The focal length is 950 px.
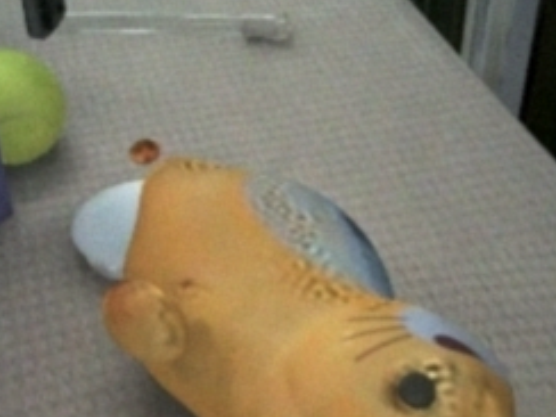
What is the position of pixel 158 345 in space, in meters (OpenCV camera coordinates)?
(-0.043, 0.050, 0.346)

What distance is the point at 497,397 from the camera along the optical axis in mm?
339

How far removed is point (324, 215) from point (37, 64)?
24.9cm

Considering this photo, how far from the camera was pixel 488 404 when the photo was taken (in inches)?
13.01

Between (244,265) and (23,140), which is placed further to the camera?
(23,140)

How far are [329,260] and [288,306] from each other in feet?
0.09

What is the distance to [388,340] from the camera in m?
0.34

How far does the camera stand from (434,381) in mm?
324

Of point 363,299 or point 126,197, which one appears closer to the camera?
point 363,299

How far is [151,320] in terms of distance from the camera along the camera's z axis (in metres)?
0.34

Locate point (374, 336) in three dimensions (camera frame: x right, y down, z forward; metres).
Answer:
(0.035, 0.046, 0.337)

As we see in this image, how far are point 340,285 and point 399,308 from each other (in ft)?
0.09

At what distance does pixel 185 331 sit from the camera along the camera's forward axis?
351 millimetres

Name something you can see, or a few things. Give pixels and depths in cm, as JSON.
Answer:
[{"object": "orange plush toy", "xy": [331, 374], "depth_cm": 32.8}, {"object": "clear tube", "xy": [108, 26], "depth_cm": 70.0}]

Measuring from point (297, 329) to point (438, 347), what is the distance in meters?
0.05

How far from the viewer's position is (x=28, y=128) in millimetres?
552

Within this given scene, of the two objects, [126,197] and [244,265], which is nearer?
[244,265]

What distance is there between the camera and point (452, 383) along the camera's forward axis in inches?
12.83
